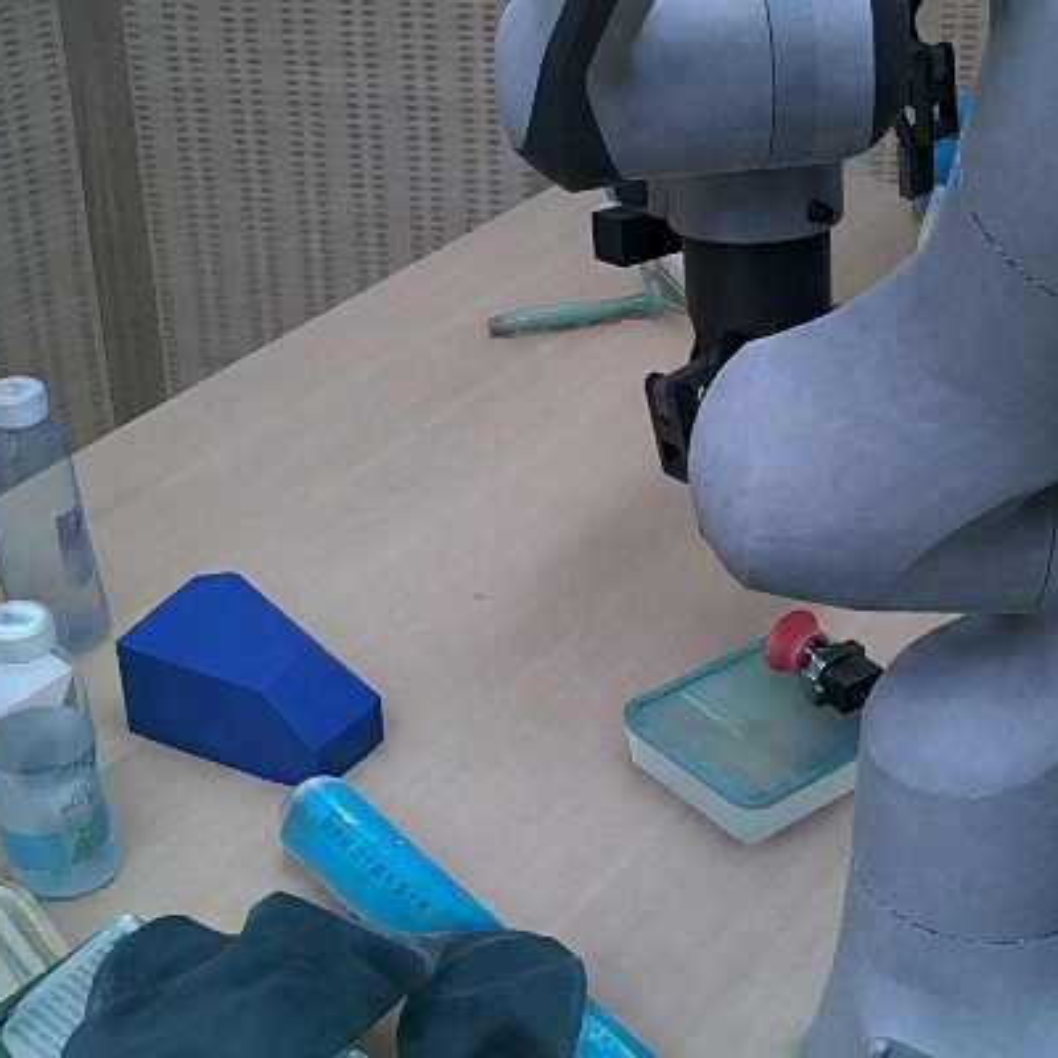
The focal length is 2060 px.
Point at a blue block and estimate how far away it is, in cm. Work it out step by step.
Pixel: (284, 683)
Edge pixels: (193, 756), (301, 629)
Span in the image = sqrt((301 - 193)^2 + (756 - 629)^2) = 167 px
Real span ≈ 9.3 cm
Depth = focal length * real span / span in the image = 2060 * 9.3 / 167 = 114.7 cm
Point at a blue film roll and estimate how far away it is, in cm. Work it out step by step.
Pixel: (331, 831)
Edge pixels: (352, 911), (413, 844)
Span in the image = sqrt((413 - 352)^2 + (911 - 844)^2) = 91 px
Real span ≈ 4.4 cm
Depth = focal length * real span / span in the image = 2060 * 4.4 / 91 = 99.6 cm
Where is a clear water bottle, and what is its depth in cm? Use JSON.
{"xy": [56, 567], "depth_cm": 119.5}
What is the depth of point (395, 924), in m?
1.00
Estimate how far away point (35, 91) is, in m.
2.12
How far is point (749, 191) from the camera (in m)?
0.98
